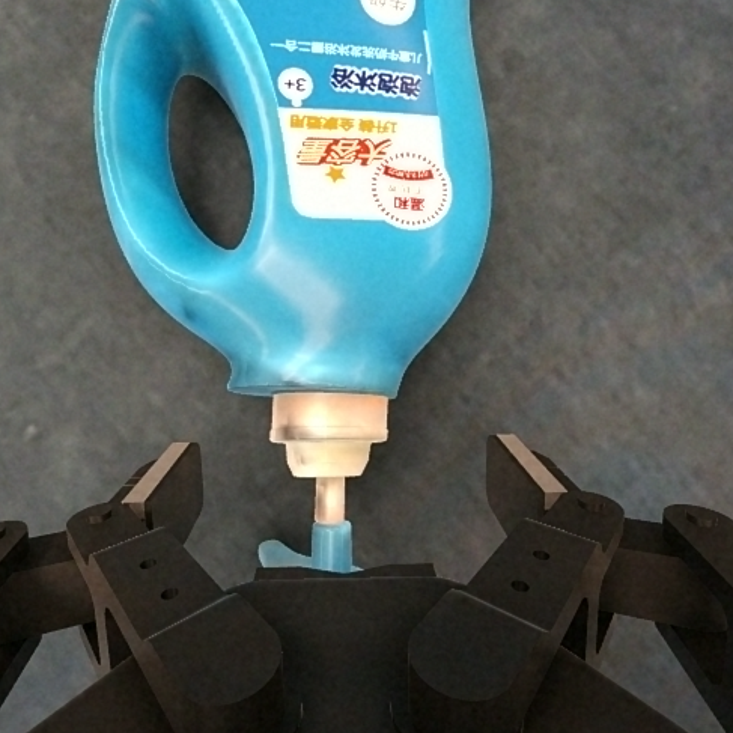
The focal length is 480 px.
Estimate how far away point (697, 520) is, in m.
0.091
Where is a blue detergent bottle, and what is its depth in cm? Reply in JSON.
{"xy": [387, 36], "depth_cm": 14.8}
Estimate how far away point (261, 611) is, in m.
0.073
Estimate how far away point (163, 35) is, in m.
0.172
